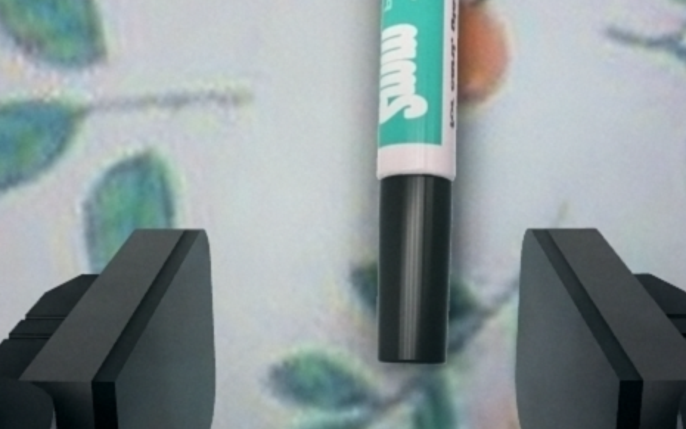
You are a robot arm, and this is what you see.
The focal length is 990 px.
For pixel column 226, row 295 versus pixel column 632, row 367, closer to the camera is pixel column 632, row 367.
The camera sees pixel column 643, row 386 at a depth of 6.7 centimetres.
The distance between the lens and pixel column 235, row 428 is 20.7 centimetres.
